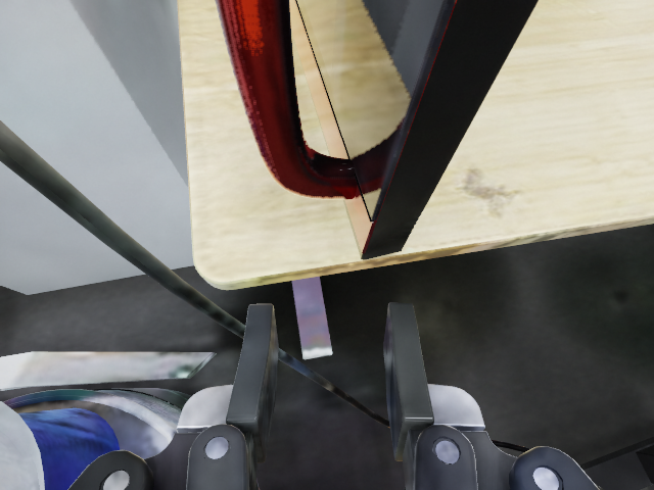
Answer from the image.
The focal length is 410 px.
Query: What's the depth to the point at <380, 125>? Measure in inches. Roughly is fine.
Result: 5 in
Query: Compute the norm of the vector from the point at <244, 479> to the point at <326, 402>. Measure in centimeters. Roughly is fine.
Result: 98 cm
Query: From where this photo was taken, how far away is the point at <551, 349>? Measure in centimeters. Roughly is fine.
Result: 105 cm
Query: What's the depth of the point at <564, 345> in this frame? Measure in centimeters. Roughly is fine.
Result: 106 cm
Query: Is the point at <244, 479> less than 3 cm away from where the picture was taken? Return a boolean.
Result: false
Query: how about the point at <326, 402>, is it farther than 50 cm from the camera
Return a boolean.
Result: true
